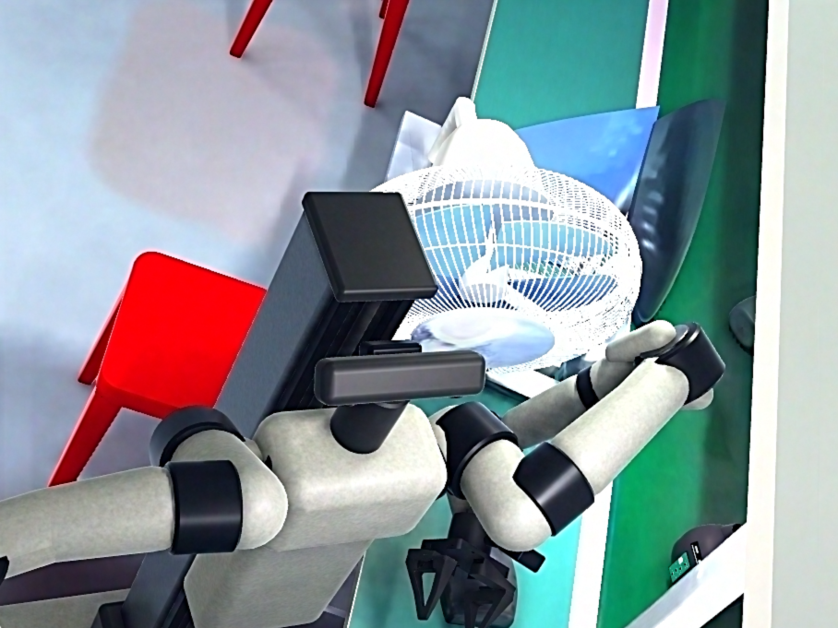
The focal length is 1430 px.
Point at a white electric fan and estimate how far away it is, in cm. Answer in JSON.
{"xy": [453, 222], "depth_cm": 163.0}
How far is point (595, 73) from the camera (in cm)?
263.7
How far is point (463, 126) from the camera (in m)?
1.841
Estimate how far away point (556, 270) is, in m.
2.315
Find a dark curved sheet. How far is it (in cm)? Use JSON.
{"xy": [679, 142], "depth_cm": 257.3}
